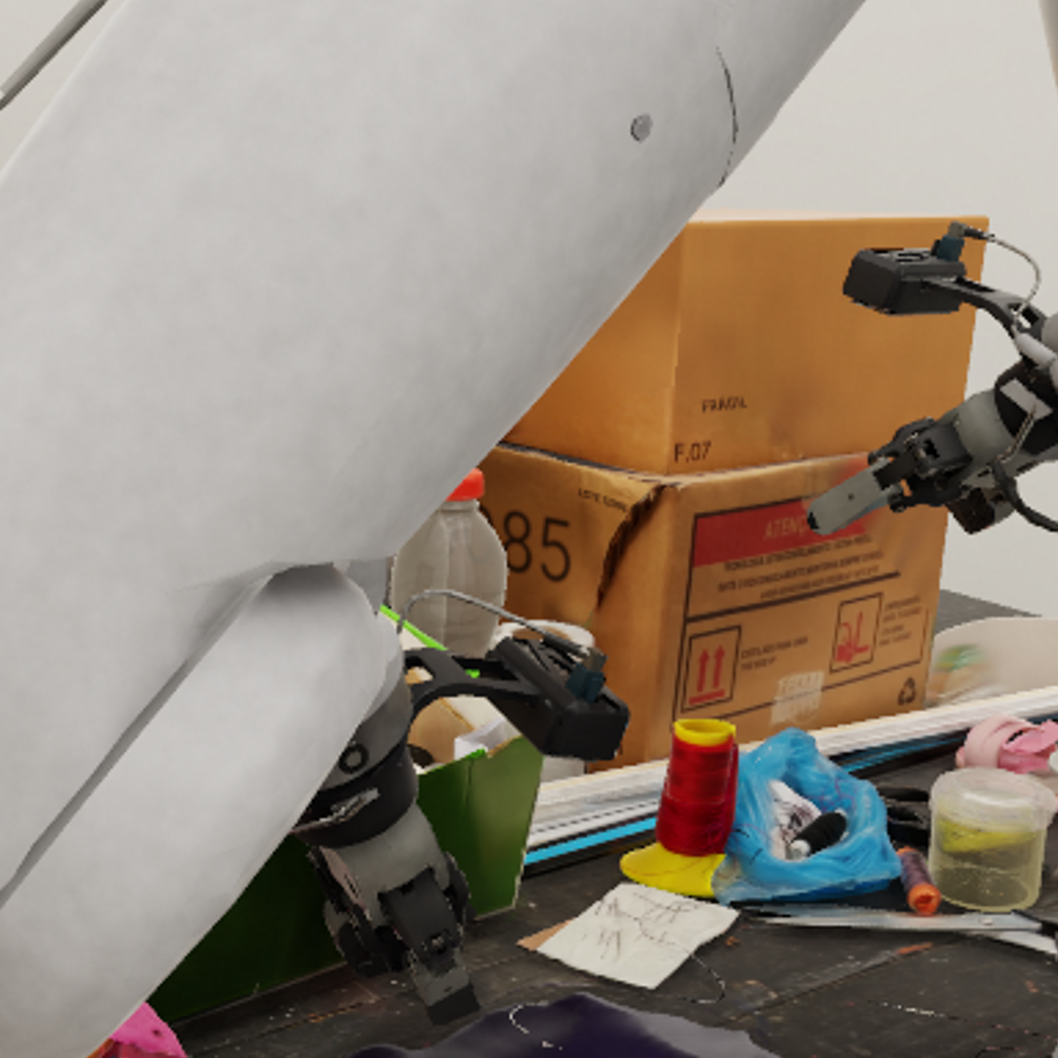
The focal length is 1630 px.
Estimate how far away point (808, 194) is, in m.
1.501
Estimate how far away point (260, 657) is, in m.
0.238
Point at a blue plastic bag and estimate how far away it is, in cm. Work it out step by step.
Pixel: (803, 761)
Edges: (736, 818), (886, 808)
Span in the image = √((886 - 736)² + (818 - 808)²) = 150 px
Physical span ≈ 9.0 cm
Depth = focal length × physical span / span in the image = 1630 × 9.0 / 150 = 97.8 cm
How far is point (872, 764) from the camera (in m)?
1.086
